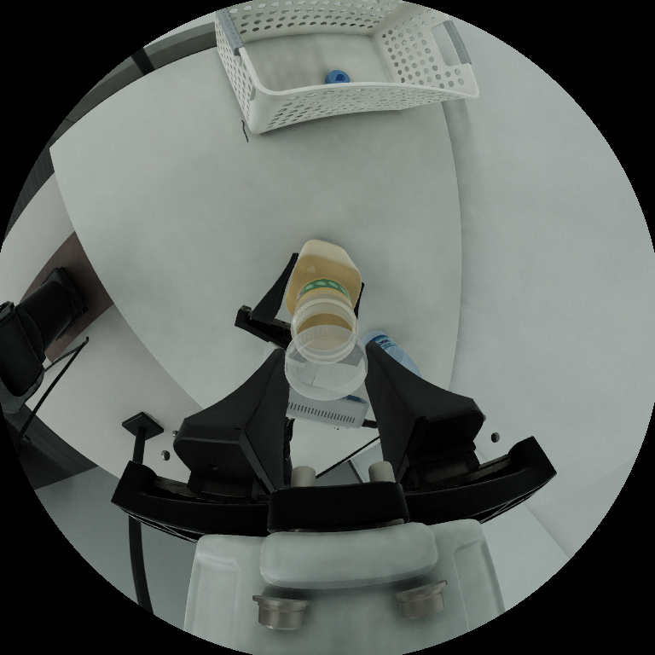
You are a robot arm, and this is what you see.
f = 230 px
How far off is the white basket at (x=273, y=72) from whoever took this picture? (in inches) ~6.0 inches.
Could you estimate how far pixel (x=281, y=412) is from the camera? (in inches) ~3.8 inches.
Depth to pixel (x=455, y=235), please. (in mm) ~393 millimetres.
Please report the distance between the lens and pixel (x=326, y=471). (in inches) ~11.4 inches.
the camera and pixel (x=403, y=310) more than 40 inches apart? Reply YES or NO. NO.
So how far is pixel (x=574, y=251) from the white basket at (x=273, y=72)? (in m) ~0.474 metres.
